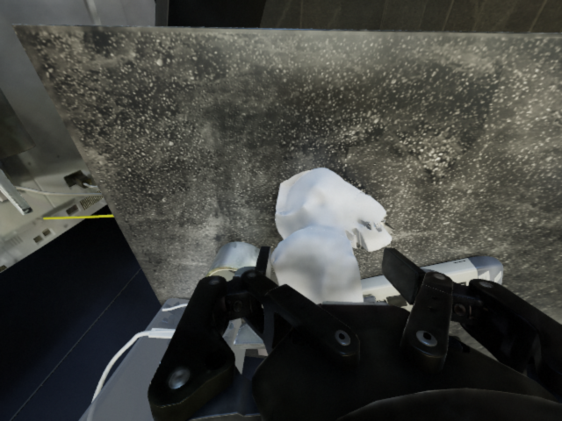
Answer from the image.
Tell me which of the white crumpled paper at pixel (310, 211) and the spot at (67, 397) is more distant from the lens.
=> The spot at (67, 397)
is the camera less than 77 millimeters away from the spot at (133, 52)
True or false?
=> False
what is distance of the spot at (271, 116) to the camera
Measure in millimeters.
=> 200 millimeters
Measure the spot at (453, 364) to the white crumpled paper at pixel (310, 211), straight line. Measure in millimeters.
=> 139 millimeters
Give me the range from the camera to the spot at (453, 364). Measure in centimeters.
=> 6.4 centimeters
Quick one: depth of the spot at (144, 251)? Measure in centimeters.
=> 33.2 centimeters
